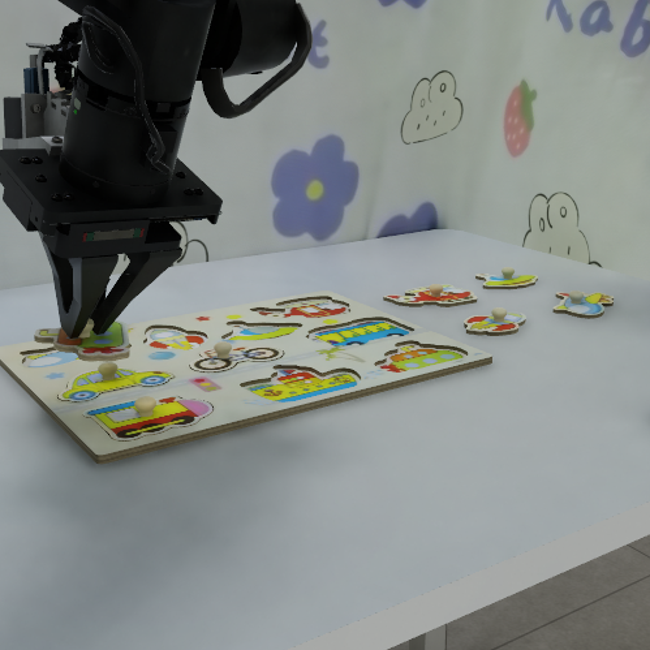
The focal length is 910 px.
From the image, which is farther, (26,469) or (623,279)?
(623,279)

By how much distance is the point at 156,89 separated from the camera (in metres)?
0.428

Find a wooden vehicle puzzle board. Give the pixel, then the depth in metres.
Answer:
(325, 340), 0.712 metres

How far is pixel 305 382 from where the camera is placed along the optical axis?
62.7 centimetres

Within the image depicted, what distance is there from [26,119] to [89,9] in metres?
0.150

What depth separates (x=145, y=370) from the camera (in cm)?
64.1

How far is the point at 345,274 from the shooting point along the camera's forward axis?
924 millimetres

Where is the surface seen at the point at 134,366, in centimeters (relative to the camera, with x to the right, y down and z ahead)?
(-13.4, 2.9, 64.9)

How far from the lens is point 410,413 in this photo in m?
0.581

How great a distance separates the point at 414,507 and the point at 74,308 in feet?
0.695

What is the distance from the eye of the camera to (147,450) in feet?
1.732

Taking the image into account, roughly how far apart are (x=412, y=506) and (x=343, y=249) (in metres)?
0.594

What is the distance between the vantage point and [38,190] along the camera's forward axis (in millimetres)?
443

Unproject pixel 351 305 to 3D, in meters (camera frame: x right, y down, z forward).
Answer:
(0.023, -0.017, 0.795)

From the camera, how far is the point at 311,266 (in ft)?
3.137

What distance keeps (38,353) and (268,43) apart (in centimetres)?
32.2

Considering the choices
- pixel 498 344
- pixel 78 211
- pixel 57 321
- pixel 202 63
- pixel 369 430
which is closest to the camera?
pixel 78 211

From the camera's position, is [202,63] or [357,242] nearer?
[202,63]
